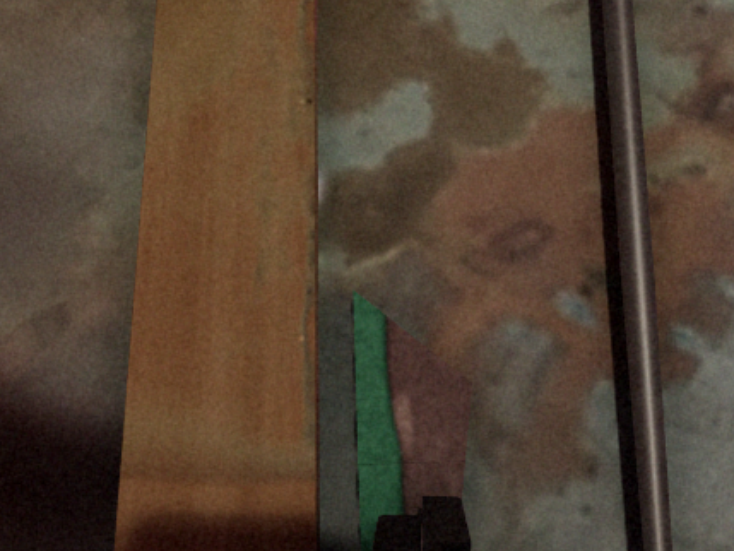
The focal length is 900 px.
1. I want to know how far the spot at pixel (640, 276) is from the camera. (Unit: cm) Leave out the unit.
18
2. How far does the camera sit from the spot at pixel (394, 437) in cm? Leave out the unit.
18
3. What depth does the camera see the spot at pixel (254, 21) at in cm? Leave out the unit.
21
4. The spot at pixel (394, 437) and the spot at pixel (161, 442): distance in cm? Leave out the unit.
4
